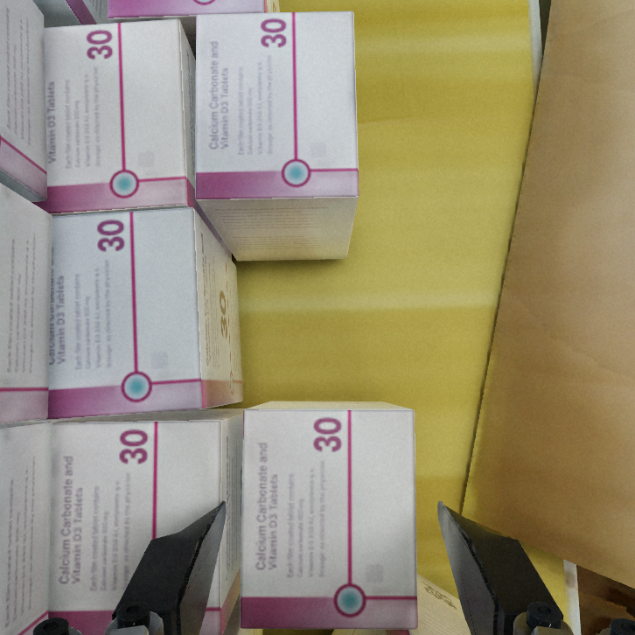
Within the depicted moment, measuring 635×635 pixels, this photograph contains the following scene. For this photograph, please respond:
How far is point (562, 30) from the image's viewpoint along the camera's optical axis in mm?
285

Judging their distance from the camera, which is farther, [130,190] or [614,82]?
[614,82]

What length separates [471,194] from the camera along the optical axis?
286 millimetres

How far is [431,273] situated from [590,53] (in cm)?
11.9

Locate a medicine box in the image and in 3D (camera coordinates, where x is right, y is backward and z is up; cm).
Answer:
[362, 479], at (1.3, -18.0, -4.7)

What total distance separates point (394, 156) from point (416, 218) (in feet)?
0.103

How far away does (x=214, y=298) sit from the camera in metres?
0.216

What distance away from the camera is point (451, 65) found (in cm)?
29.3

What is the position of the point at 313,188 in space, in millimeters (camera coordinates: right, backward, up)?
(-1, -190, 40)

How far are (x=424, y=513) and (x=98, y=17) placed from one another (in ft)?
0.783

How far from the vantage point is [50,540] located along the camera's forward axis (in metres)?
0.179

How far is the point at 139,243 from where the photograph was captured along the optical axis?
18.8 centimetres

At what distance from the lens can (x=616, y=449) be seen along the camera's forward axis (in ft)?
0.749

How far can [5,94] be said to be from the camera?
0.167m

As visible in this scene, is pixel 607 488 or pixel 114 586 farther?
pixel 607 488

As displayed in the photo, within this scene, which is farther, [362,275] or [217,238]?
[362,275]

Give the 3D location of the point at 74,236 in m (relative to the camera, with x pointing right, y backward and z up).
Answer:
(-0.074, -0.188, 0.025)

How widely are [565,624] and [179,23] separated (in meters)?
0.193
